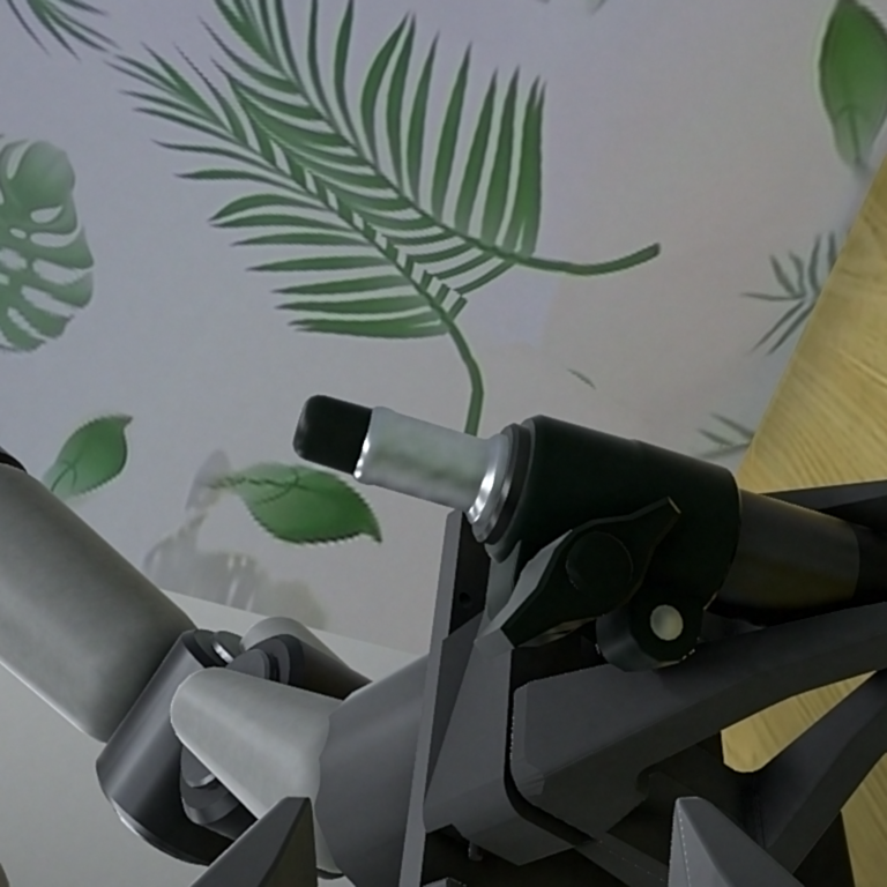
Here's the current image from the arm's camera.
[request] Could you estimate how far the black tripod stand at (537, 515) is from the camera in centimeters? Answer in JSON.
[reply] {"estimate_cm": 16.2}
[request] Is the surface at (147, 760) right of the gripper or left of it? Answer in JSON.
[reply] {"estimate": "left"}
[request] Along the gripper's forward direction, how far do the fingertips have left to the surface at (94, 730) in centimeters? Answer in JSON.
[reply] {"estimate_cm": 20.6}
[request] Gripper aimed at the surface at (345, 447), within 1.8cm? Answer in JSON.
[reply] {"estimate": false}
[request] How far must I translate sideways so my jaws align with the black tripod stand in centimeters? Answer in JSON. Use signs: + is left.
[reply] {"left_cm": -0.8}
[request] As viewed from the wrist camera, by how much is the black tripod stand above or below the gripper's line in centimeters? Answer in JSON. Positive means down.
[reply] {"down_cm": -0.9}
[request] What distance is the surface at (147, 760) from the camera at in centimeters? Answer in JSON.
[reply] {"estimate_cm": 32.7}
